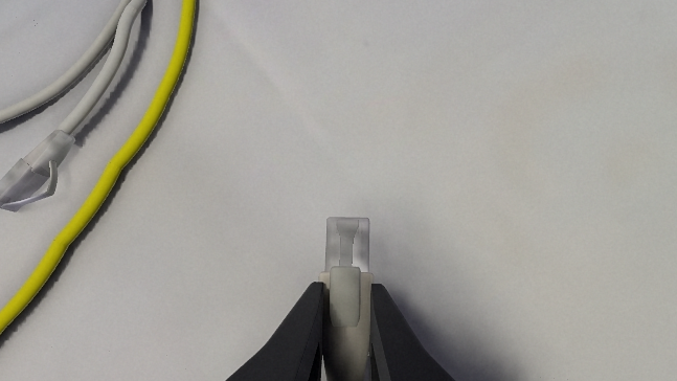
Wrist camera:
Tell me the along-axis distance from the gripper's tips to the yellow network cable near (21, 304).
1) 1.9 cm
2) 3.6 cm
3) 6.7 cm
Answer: 2) 3.6 cm
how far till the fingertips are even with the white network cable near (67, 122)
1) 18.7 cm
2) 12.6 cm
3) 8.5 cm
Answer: 3) 8.5 cm
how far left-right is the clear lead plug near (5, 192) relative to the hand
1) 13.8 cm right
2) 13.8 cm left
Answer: 2) 13.8 cm left
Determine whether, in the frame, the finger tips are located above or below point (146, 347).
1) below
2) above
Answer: 2) above
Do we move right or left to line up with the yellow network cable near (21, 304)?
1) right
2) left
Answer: 2) left
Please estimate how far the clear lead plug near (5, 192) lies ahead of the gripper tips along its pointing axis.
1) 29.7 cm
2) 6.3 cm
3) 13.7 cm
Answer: 2) 6.3 cm
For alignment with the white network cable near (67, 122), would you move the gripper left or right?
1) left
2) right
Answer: 1) left
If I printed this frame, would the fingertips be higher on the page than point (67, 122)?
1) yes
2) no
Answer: 2) no
